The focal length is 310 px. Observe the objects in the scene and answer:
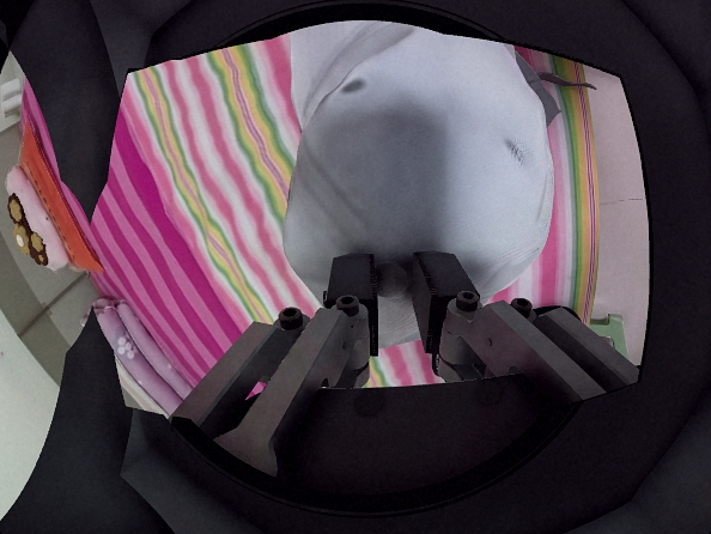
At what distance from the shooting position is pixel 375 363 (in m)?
0.599

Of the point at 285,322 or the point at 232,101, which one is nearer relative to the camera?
the point at 285,322

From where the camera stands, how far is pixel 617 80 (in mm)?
475

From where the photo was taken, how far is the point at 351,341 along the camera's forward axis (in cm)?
6.5

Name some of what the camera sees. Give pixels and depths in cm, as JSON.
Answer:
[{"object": "pink pillow", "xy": [31, 230], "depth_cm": 79.1}]

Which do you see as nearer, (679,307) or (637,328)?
(679,307)

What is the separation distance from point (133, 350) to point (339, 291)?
1.469m

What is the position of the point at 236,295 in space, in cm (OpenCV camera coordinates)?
(-26.7, 6.3, 64.9)

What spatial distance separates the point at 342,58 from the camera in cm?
13.4

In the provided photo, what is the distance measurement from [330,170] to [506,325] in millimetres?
68

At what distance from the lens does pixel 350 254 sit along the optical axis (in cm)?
10.4

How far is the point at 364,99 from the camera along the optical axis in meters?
0.087

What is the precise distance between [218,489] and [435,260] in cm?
9.0

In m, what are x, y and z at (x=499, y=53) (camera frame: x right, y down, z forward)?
(0.059, -0.088, 0.095)

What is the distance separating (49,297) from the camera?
3.298 ft

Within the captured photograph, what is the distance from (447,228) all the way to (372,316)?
0.147 feet

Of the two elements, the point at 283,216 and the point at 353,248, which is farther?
the point at 283,216

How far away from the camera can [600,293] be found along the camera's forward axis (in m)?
0.841
